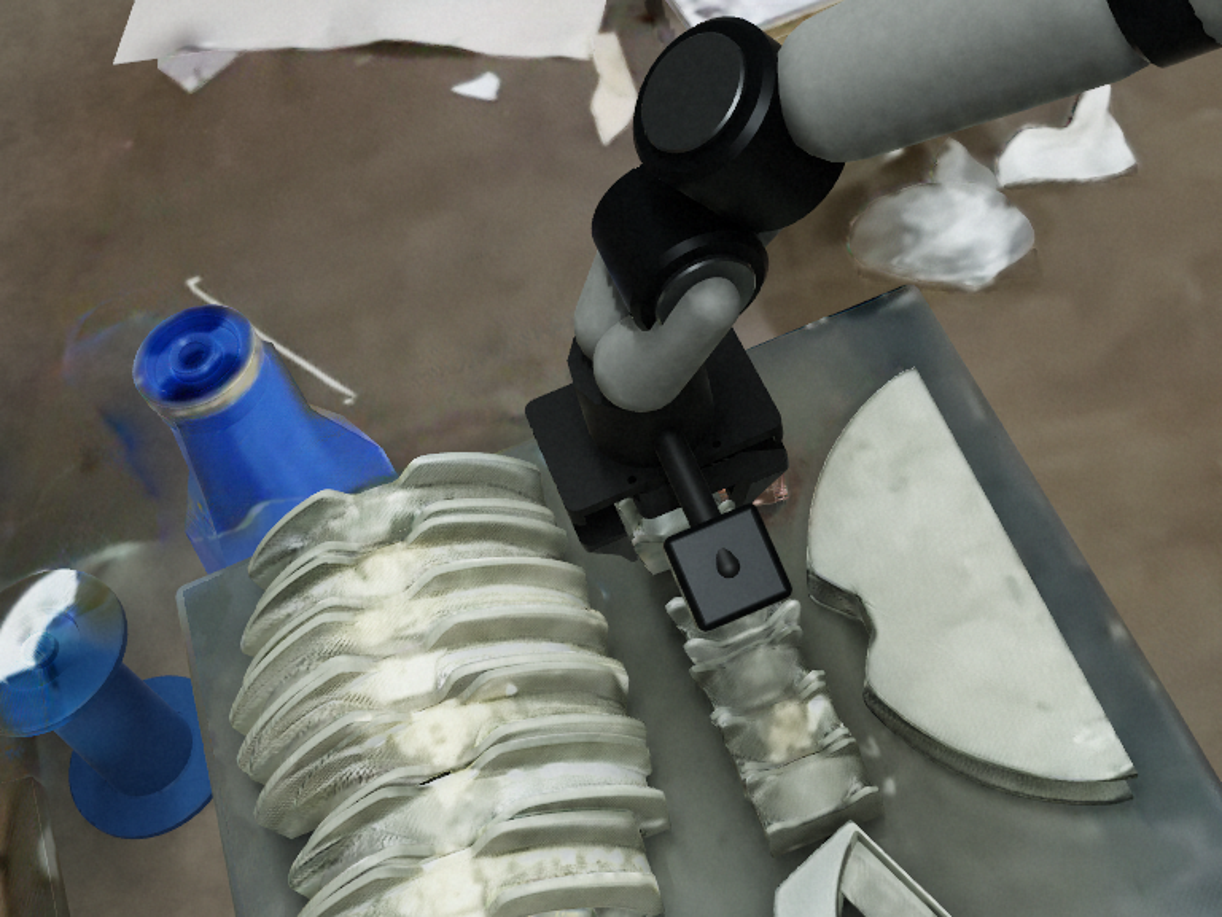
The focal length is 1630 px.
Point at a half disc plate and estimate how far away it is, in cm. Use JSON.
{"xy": [961, 656], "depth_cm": 75.9}
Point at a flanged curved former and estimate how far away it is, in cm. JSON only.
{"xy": [260, 707], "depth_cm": 81.2}
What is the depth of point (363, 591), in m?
0.803
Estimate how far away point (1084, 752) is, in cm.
72.3
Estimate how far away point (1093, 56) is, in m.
0.507
